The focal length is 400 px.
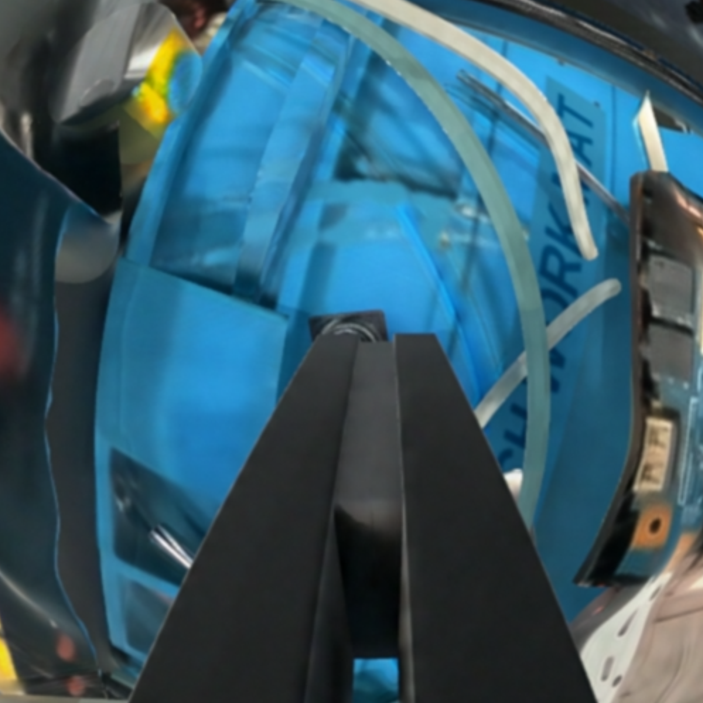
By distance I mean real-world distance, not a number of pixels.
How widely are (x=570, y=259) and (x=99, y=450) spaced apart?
131 mm

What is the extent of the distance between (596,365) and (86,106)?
0.146 metres

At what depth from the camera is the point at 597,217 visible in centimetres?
8.6

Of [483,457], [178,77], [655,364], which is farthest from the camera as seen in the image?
[178,77]

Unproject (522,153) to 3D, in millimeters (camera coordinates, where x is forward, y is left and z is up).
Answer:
(88, -44, 52)

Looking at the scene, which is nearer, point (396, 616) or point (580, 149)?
point (396, 616)

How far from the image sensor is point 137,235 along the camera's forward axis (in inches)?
3.51

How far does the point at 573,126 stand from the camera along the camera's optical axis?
8.6 centimetres

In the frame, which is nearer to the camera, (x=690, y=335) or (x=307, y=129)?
(x=690, y=335)

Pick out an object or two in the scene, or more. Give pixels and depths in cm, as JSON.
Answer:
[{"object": "grey-green cable", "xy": [490, 193], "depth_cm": 6.6}, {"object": "cream ribbon strip", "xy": [651, 126], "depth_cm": 8.1}, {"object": "thin metal screwdriver", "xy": [531, 126], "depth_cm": 8.4}]

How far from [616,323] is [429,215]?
0.056 metres

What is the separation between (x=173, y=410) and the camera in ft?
0.276

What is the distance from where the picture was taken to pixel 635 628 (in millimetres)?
64

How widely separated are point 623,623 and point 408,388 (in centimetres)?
8.7

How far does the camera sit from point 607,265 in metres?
0.086

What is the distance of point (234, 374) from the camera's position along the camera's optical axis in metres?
0.082

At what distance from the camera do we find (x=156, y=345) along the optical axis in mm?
83

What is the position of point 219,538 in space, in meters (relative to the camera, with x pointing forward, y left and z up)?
(0.023, 0.009, -0.012)
